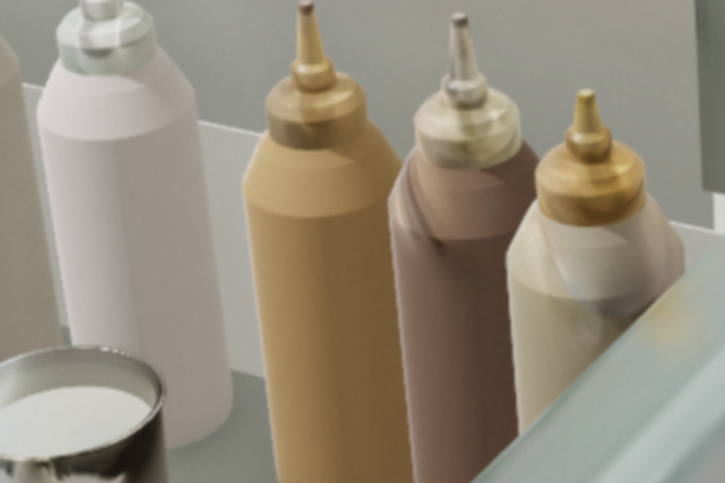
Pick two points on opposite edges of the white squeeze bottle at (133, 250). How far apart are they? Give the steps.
Actual size: about 5.6 cm
Edges: (59, 260), (213, 240)
Size in pixels = sqrt((213 - 59)^2 + (260 - 240)^2) = 155 px
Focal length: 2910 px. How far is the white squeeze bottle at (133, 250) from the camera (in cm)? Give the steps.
Distance = focal length * actual size / size in pixels = 2910 * 5.6 / 155 = 105.1 cm
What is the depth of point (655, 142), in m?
0.975
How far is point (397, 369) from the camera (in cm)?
100.6
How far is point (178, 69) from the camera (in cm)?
103.3
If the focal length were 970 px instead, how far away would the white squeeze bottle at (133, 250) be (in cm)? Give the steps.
Distance = focal length * actual size / size in pixels = 970 * 5.6 / 155 = 35.0 cm
